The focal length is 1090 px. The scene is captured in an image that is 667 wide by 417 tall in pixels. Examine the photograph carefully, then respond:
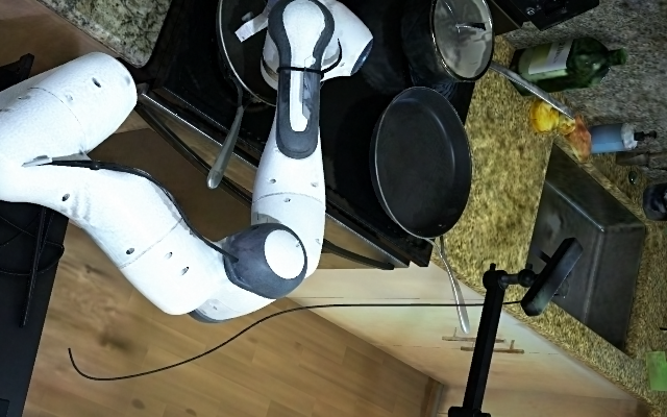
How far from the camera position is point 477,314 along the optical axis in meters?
2.82

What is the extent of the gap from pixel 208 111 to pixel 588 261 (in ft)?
5.48

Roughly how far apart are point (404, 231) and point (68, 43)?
2.545 ft

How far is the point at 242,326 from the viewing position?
3.20 meters

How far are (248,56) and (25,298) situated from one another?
57.0 centimetres

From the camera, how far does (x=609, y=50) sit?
249.2 centimetres

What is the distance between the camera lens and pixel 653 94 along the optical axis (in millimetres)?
2690

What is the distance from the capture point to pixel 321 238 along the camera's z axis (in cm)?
158.6

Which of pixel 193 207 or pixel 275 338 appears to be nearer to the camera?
pixel 193 207

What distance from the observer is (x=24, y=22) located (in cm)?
192.3

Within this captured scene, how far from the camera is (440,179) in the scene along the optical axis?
2320 mm

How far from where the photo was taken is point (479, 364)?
1.77 m

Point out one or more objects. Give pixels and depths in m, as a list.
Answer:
- green bottle (575,58): 2.499 m
- frying pan (411,131): 2.258 m
- cooking pot (415,33): 2.213 m

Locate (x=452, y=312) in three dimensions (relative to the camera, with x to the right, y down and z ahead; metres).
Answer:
(0.315, 0.273, 2.867)

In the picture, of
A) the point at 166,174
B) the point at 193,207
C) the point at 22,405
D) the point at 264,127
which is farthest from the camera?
the point at 193,207

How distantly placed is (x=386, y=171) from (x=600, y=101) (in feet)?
2.82

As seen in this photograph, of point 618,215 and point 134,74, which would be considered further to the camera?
point 618,215

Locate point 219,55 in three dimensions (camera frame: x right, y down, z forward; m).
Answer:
(-0.199, -0.266, 1.898)
